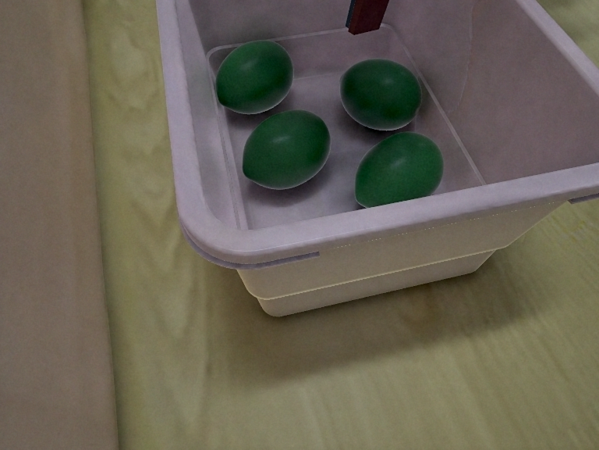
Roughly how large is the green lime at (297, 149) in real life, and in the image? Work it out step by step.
Actual span: about 6.6 cm
Opposite edges: (243, 149), (330, 149)
Span in pixels = 330 - 243 = 87 px
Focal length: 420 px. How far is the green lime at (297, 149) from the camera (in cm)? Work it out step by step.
Distance from the camera = focal length * actual span / span in pixels = 420 * 6.6 / 87 = 31.9 cm
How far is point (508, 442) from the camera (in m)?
0.247
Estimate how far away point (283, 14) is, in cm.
35.8
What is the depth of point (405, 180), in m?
0.282
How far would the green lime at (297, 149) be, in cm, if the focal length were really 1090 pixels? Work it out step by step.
Distance from the camera = focal length * actual span / span in pixels = 1090 * 6.6 / 87 = 82.7 cm
